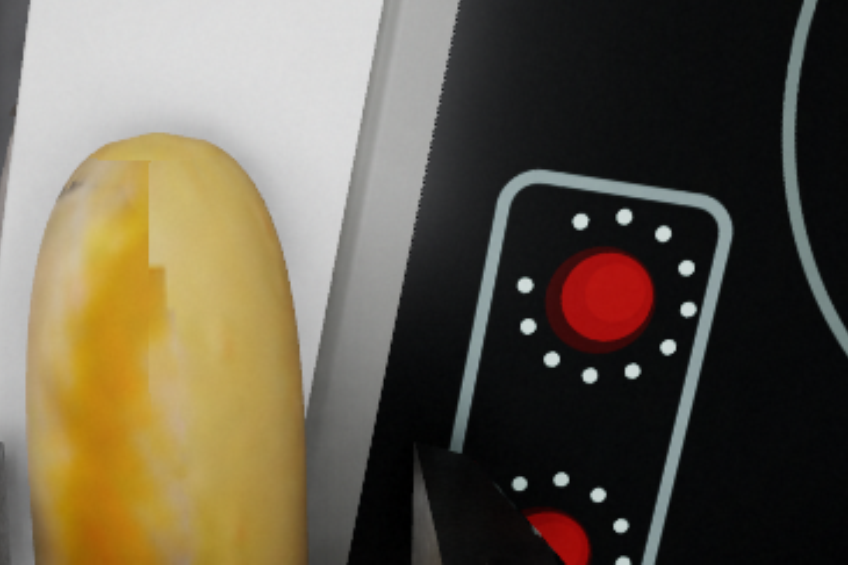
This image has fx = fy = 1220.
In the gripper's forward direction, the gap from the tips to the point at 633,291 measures 0.4in.
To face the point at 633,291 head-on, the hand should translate 2.3in to the right and 1.2in up.
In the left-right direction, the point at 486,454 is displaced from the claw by 1.5in to the right.
